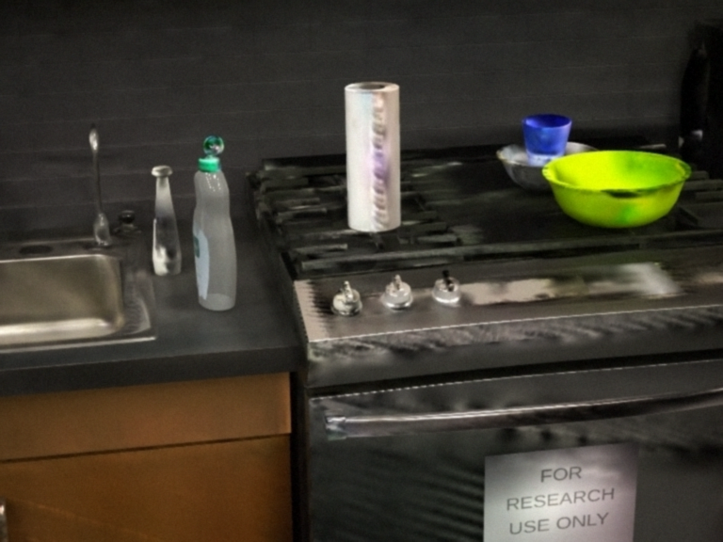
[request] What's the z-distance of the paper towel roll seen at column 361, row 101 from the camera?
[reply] ~1.99 m.
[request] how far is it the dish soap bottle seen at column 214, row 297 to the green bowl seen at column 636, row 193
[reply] ~0.62 m.
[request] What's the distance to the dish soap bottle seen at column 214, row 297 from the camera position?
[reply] ~2.03 m.
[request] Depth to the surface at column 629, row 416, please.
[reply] ~1.92 m.
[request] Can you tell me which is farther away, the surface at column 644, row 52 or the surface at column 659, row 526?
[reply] The surface at column 644, row 52.
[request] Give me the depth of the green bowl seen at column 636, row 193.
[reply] ~1.99 m.
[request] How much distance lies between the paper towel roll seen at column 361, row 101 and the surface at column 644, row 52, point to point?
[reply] ~0.76 m.
